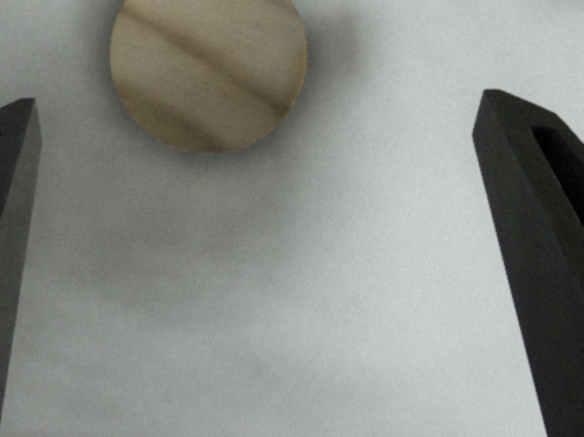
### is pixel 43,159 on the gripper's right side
No.

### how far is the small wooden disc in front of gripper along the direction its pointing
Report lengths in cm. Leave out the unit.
1.7

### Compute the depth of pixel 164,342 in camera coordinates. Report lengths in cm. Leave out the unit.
16.9

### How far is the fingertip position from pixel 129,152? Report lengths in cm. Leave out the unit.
4.5

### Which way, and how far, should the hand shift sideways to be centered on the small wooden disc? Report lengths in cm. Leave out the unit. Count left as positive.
+0.9

